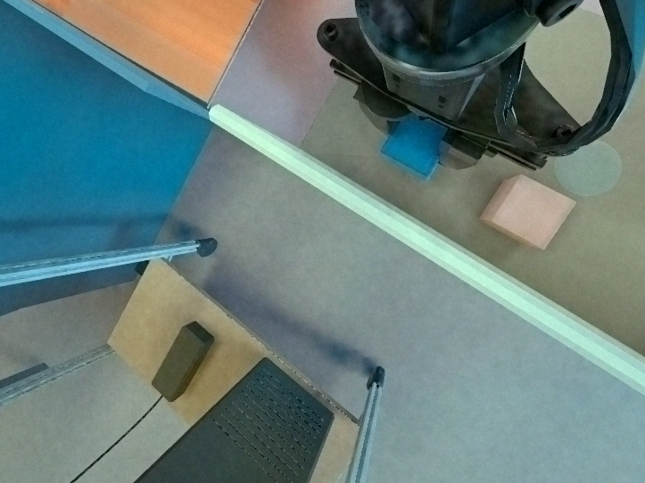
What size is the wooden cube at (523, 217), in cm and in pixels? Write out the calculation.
Actual span ~ 3.4 cm
Edge pixels: (512, 238), (542, 184)
Apparent span = sqrt((542 - 512)**2 + (238 - 184)**2) = 62 px
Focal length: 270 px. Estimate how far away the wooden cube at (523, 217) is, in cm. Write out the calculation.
Depth = focal length * actual span / apparent span = 270 * 3.4 / 62 = 14.8 cm
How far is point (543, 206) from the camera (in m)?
0.141
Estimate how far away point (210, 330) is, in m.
0.541
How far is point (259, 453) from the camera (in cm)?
35.1
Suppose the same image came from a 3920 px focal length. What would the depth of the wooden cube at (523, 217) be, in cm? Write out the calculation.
Depth = focal length * actual span / apparent span = 3920 * 3.4 / 62 = 215.0 cm
